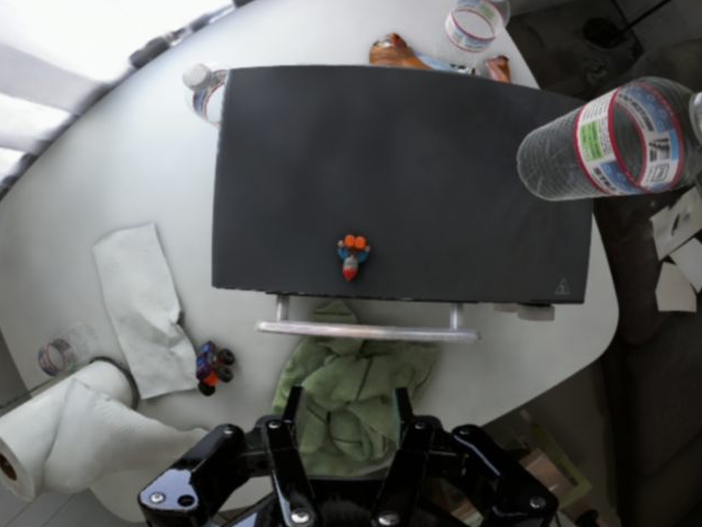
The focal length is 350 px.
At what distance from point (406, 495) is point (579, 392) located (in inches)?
64.84

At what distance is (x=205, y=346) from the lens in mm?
500

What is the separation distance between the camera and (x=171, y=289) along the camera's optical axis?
0.503 metres

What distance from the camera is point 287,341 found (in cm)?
51.0

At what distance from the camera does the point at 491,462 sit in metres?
0.109

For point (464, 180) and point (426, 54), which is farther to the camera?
point (426, 54)

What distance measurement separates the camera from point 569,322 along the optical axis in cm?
49.7

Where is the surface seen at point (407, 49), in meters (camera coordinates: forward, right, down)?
(0.447, 0.082, -0.311)

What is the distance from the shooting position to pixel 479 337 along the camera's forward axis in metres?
0.291

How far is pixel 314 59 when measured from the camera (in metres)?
0.461

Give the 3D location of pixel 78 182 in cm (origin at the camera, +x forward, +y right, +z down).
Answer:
(48.9, -48.5, -14.4)

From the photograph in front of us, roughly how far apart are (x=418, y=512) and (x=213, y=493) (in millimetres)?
78

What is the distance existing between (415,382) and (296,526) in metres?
0.412

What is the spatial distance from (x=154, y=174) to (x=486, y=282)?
49.2 centimetres

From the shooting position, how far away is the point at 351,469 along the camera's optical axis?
0.529 metres

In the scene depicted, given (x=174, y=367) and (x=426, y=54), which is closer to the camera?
(x=426, y=54)

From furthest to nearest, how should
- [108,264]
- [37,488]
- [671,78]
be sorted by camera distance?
[671,78]
[108,264]
[37,488]
